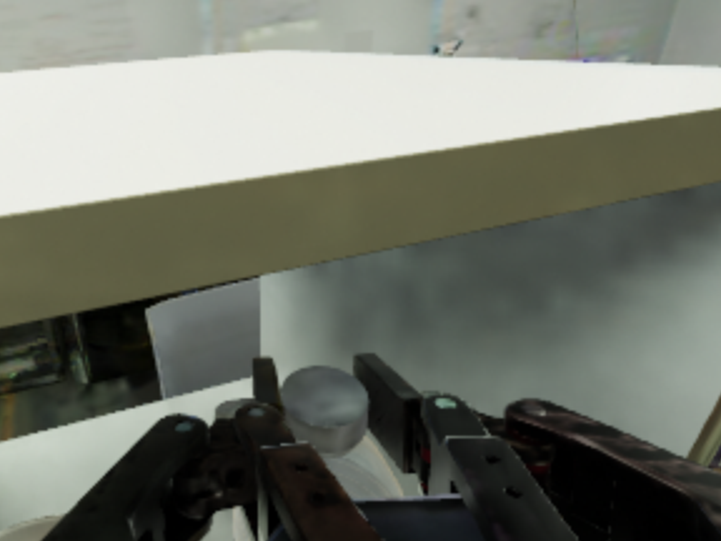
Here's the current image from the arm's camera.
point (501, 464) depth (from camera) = 101 millimetres.
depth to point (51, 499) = 296 millimetres.
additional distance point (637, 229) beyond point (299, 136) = 84 millimetres.
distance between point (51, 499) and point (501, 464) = 349 millimetres.
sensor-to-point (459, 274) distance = 210 millimetres.
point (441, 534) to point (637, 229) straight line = 102 millimetres.
